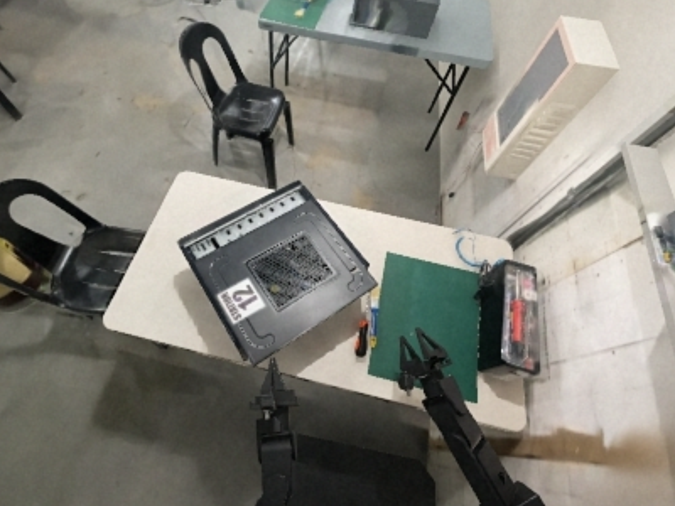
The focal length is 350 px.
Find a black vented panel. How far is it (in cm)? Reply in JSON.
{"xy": [260, 343], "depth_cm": 83.9}
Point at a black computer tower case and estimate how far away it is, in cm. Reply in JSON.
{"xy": [240, 226], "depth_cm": 104.5}
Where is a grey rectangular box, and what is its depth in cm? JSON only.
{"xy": [375, 7], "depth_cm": 170.6}
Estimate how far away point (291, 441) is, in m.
0.703
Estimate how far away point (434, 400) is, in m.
0.789
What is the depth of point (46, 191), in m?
1.315
